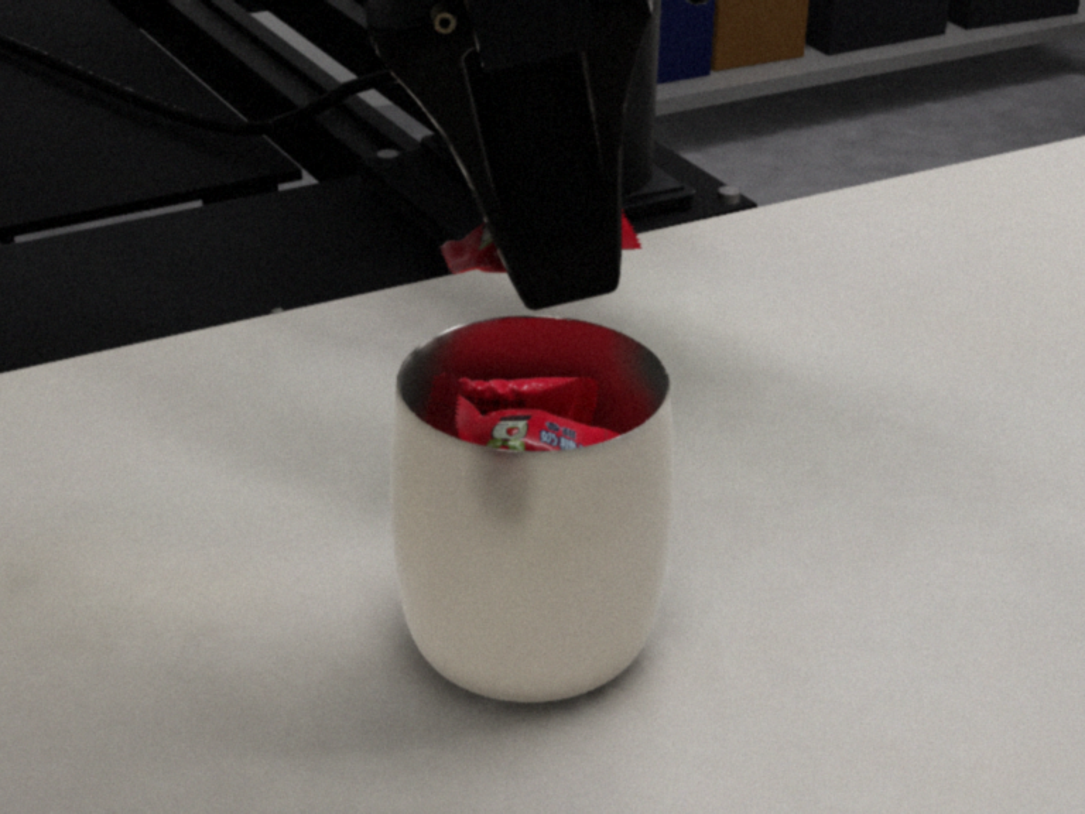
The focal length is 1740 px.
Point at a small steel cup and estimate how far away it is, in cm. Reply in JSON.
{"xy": [485, 587], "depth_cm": 40.4}
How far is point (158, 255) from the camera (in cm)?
66.3
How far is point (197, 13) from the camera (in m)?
0.88
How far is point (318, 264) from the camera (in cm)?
66.4
